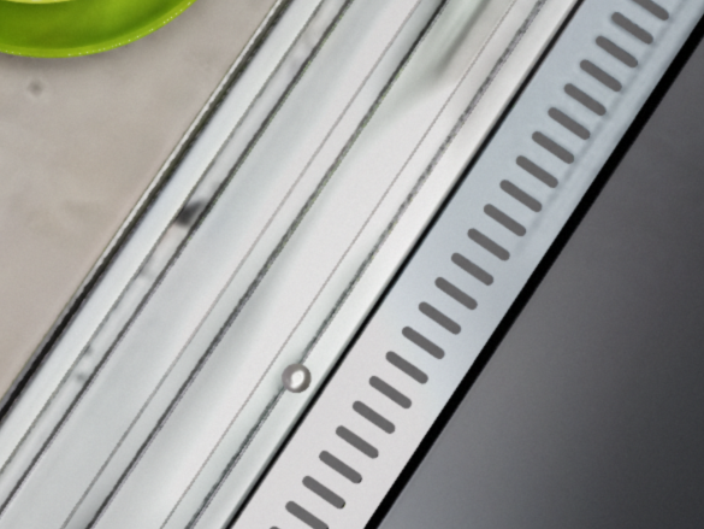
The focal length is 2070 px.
Please verify whether the lens is less than 170 cm from the spot at 187,184.
yes
Estimate the distance from the camera to the spot at 240,204.
76.7 cm
Please give distance of the spot at 560,177 from the spot at 288,95.
10.6 cm
How far from the spot at 219,30 is the spot at 187,184?
5.9 cm
Along the viewing direction, how far away is the spot at 288,95?
77.3 cm
